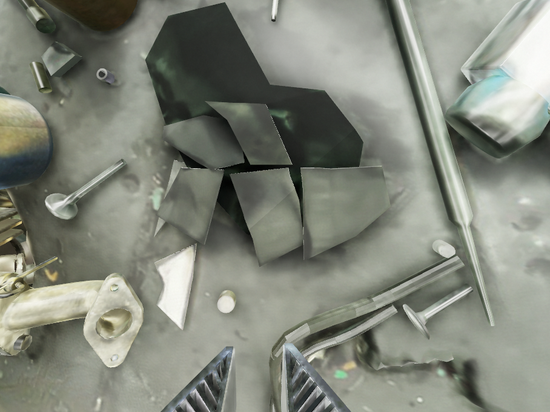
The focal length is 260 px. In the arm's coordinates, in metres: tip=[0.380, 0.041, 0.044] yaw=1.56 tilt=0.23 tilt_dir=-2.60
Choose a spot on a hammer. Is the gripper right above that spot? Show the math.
Hammer: at (535, 77)
Going straight down, the gripper lands at: (282, 271)
Error right in the picture ≈ 0.126 m
Error up in the picture ≈ 0.119 m
Picture right, in the arm's axes = (cos(yaw), sin(yaw)) = (cos(1.56), sin(1.56)) = (0.011, 1.000)
Picture up, in the arm's axes = (-sin(yaw), cos(yaw)) = (-1.000, 0.011)
Move = error right × picture right + error up × picture up = 0.126 × (0.011, 1.000) + 0.119 × (-1.000, 0.011) = (-0.118, 0.127) m
New position = tip + move = (0.380, 0.041) + (-0.118, 0.127) = (0.262, 0.168) m
Length of the move = √((-0.118)² + 0.127²) = 0.173 m
Lined up (within 0.02 m)? 0.173 ≥ 0.02, so no
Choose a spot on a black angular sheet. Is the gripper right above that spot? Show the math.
Black angular sheet: at (202, 63)
Going straight down, the gripper lands at: (282, 271)
Error right in the picture ≈ -0.054 m
Error up in the picture ≈ 0.142 m
Picture right, in the arm's axes = (cos(yaw), sin(yaw)) = (cos(1.56), sin(1.56)) = (0.011, 1.000)
Picture up, in the arm's axes = (-sin(yaw), cos(yaw)) = (-1.000, 0.011)
Move = error right × picture right + error up × picture up = -0.054 × (0.011, 1.000) + 0.142 × (-1.000, 0.011) = (-0.143, -0.052) m
New position = tip + move = (0.380, 0.041) + (-0.143, -0.052) = (0.237, -0.011) m
Length of the move = √((-0.143)² + (-0.052)²) = 0.152 m
Lined up (within 0.02 m)? 0.152 ≥ 0.02, so no
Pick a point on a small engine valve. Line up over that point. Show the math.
Small engine valve: at (63, 210)
Going straight down, the gripper lands at: (282, 271)
Error right in the picture ≈ -0.159 m
Error up in the picture ≈ 0.042 m
Picture right, in the arm's axes = (cos(yaw), sin(yaw)) = (cos(1.56), sin(1.56)) = (0.011, 1.000)
Picture up, in the arm's axes = (-sin(yaw), cos(yaw)) = (-1.000, 0.011)
Move = error right × picture right + error up × picture up = -0.159 × (0.011, 1.000) + 0.042 × (-1.000, 0.011) = (-0.044, -0.159) m
New position = tip + move = (0.380, 0.041) + (-0.044, -0.159) = (0.336, -0.118) m
Length of the move = √((-0.044)² + (-0.159)²) = 0.165 m
Already lined up (within 0.02 m)? 0.165 ≥ 0.02, so no
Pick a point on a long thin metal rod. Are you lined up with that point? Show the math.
Long thin metal rod: at (407, 48)
Going straight down, the gripper lands at: (282, 271)
Error right in the picture ≈ 0.077 m
Error up in the picture ≈ 0.149 m
Picture right, in the arm's axes = (cos(yaw), sin(yaw)) = (cos(1.56), sin(1.56)) = (0.011, 1.000)
Picture up, in the arm's axes = (-sin(yaw), cos(yaw)) = (-1.000, 0.011)
Move = error right × picture right + error up × picture up = 0.077 × (0.011, 1.000) + 0.149 × (-1.000, 0.011) = (-0.148, 0.079) m
New position = tip + move = (0.380, 0.041) + (-0.148, 0.079) = (0.232, 0.120) m
Length of the move = √((-0.148)² + 0.079²) = 0.168 m
Lined up (within 0.02 m)? 0.168 ≥ 0.02, so no
